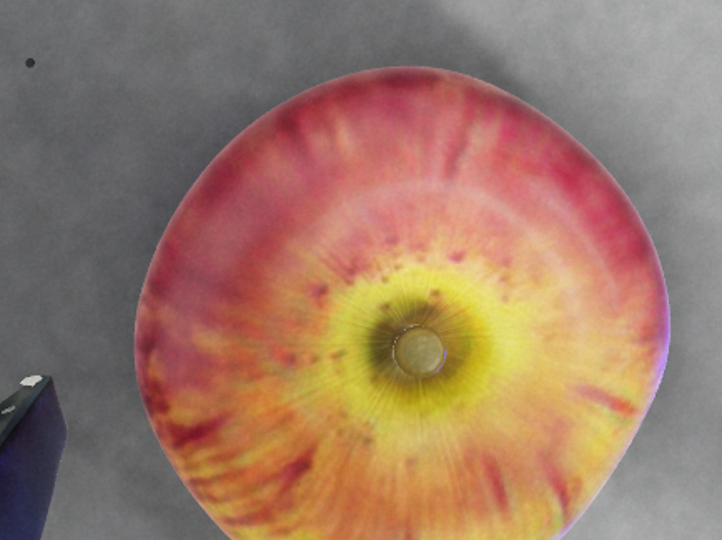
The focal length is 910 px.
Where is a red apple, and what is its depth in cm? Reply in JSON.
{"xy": [375, 323], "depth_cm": 10.9}
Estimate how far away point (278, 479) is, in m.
0.10
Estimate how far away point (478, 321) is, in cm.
10.8
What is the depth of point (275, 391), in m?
0.10
